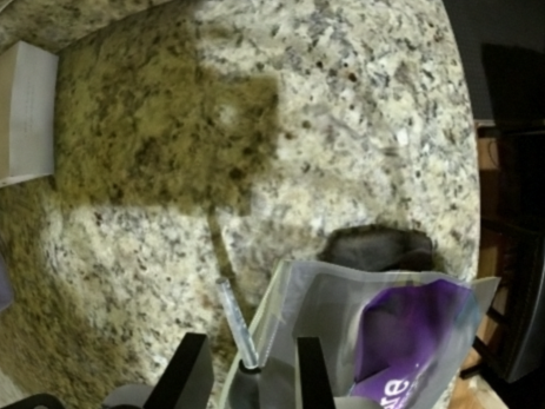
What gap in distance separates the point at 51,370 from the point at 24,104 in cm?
28.1

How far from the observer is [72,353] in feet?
0.610

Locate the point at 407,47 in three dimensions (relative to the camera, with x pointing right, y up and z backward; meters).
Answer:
(0.087, 0.103, -0.141)

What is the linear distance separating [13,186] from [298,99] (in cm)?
25.9

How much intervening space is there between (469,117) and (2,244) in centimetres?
42.5

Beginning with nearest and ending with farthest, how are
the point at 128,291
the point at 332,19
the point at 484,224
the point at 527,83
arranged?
the point at 332,19 → the point at 128,291 → the point at 484,224 → the point at 527,83

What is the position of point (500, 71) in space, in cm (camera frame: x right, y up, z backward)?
(111.6, 67.1, -87.7)

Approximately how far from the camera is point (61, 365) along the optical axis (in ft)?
0.626

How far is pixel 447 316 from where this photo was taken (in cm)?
12.1

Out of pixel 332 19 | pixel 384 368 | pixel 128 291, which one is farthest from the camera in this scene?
pixel 128 291

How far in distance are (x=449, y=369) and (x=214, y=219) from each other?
0.587 feet

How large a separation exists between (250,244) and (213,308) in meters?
0.052

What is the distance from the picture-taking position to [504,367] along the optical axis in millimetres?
597

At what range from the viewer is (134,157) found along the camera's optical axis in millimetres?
159

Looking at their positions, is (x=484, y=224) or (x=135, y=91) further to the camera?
(x=484, y=224)

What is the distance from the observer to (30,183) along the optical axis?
0.546 feet

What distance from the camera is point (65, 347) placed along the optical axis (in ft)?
0.610

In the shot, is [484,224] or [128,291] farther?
[484,224]

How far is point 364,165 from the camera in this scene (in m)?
0.152

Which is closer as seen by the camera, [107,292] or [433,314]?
[433,314]

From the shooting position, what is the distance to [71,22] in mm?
125

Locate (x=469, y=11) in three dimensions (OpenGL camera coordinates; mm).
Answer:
(967, 980, -847)

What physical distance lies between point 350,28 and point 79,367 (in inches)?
14.54
